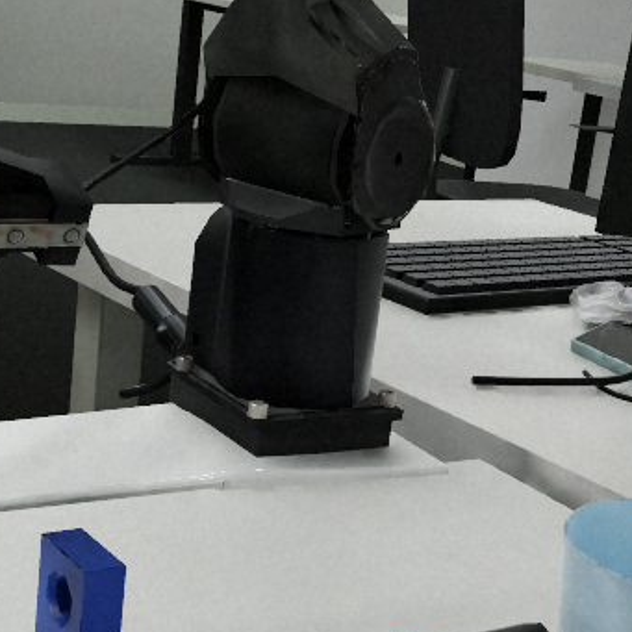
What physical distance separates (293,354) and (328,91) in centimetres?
11.7

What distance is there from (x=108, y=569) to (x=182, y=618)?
210 mm

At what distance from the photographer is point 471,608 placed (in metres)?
0.555

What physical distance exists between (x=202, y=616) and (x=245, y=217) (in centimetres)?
20.5

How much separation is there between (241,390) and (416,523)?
0.345 ft

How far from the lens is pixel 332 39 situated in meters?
0.624

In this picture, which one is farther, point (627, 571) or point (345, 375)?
point (345, 375)

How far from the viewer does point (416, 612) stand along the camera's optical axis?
546mm

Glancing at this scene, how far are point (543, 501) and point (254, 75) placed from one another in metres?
0.229

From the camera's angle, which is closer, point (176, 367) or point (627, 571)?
point (627, 571)

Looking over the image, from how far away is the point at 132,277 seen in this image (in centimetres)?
105.9

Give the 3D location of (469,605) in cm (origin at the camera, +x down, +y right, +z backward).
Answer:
(10.8, 5.8, -55.8)

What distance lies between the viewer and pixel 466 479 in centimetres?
69.5

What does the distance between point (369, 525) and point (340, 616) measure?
3.62 inches

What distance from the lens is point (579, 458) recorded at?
0.753 meters

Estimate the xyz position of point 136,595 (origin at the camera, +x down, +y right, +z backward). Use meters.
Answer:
(0.100, -0.064, -0.533)

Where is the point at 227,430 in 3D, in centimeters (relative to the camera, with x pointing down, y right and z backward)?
(5.3, -4.1, -68.8)

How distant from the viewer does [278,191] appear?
671 millimetres

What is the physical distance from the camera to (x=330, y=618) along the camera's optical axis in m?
0.533

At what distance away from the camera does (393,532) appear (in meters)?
0.620
